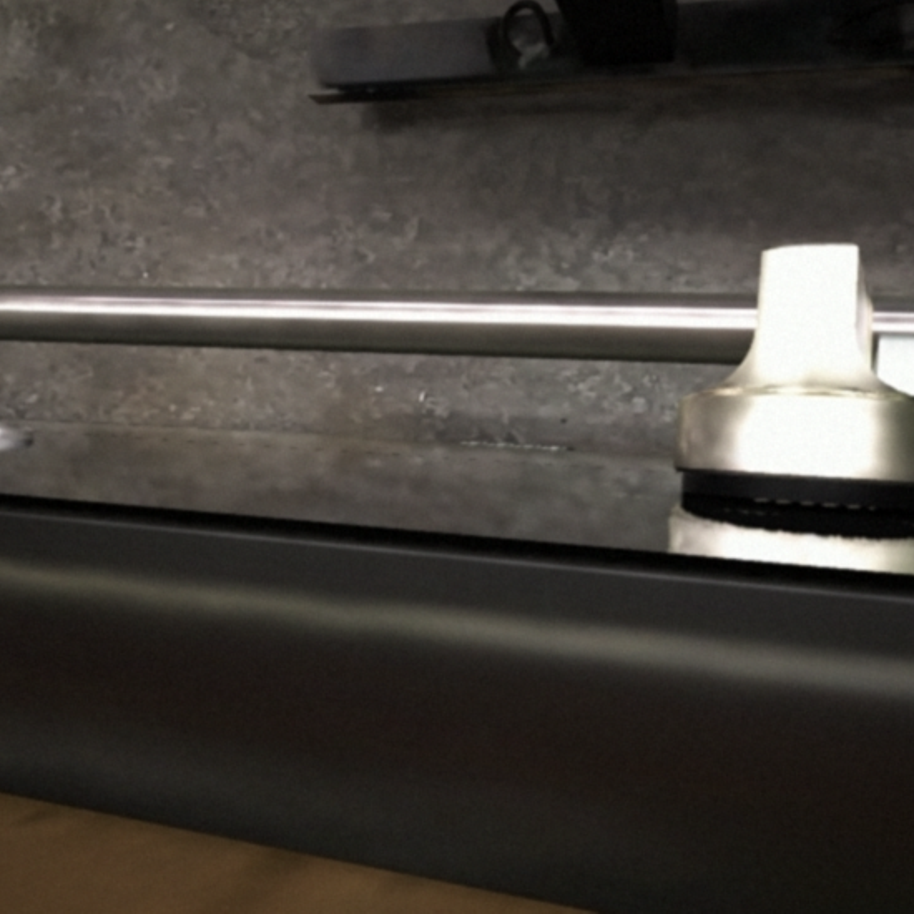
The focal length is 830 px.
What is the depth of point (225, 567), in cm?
6.1
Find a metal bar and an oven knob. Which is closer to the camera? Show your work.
Metal bar: at (77, 308), depth: about 25.0 cm
Oven knob: at (823, 439), depth: about 9.3 cm
Compare the depths: 9.3 < 25.0
Closer: oven knob
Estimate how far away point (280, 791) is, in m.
0.060
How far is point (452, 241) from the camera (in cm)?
85.0
